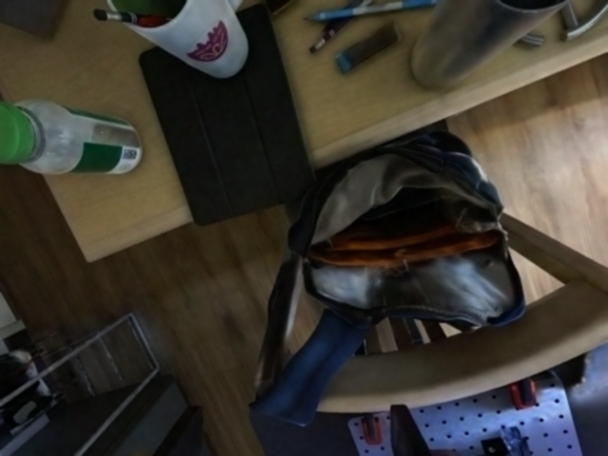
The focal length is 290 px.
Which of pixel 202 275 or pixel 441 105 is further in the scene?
pixel 202 275

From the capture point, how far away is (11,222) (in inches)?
55.72

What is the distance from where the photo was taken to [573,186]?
41.37 inches

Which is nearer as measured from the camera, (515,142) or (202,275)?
(515,142)

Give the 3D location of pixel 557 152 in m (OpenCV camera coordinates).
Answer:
(0.910, -0.271, 1.037)

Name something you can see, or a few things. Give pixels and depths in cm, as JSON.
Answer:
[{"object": "metal loop stand", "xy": [573, 32], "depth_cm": 32.6}, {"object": "backpack", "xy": [435, 257], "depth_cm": 39.8}, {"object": "black tablet case", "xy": [237, 138], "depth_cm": 40.0}, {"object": "jar", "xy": [76, 135], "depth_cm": 31.7}]

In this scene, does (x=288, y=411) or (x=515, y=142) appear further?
(x=515, y=142)

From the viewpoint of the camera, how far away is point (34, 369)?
1.281 metres

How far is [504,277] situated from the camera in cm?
35.8

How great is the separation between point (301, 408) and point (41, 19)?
618 millimetres

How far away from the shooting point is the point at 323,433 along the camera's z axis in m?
0.475

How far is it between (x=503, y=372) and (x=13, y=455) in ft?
6.430

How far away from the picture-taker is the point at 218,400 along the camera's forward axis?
1.454m

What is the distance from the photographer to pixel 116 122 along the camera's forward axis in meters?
0.387

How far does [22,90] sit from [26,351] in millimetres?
1361

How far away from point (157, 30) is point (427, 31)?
0.250 metres

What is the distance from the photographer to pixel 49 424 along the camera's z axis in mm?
1425

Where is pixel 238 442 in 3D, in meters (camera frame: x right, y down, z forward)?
(-0.335, 1.104, 1.487)
